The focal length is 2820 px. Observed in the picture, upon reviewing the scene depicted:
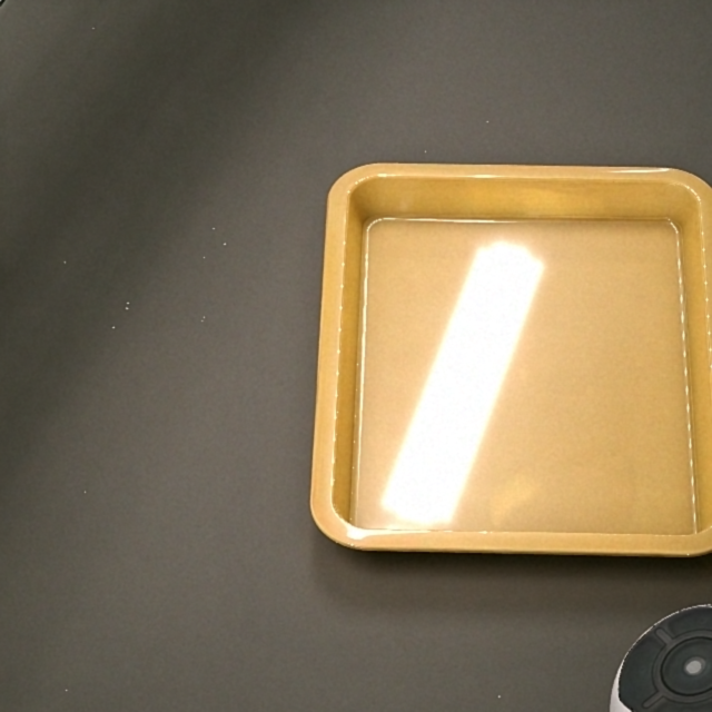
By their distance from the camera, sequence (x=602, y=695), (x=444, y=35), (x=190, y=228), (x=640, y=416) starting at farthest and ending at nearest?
(x=444, y=35), (x=190, y=228), (x=640, y=416), (x=602, y=695)

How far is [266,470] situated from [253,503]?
28mm

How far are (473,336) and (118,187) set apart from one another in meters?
0.285

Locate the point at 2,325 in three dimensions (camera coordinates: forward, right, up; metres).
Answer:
(1.881, -0.236, 0.020)

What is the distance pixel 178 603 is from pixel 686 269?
0.425m

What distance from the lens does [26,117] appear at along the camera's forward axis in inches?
79.30

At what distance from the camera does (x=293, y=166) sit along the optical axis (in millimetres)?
1976

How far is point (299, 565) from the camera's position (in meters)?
1.743

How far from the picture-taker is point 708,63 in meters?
2.039

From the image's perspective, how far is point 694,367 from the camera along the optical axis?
1.830 meters

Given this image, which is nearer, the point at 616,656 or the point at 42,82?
the point at 616,656

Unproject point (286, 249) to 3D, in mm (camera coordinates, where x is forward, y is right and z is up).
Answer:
(1923, -47, 72)

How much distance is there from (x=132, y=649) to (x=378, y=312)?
0.308m

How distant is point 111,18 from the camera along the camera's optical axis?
208.3 cm

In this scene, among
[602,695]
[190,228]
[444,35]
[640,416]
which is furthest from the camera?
[444,35]

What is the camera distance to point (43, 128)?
6.583 feet

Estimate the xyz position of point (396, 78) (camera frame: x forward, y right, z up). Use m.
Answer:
(2.034, 0.029, 0.200)

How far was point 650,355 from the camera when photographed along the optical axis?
1.847m

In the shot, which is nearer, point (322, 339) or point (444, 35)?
point (322, 339)

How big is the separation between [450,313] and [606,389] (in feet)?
0.399

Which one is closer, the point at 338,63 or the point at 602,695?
the point at 602,695

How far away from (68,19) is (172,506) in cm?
47.1

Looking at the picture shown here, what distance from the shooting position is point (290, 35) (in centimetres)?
206.7
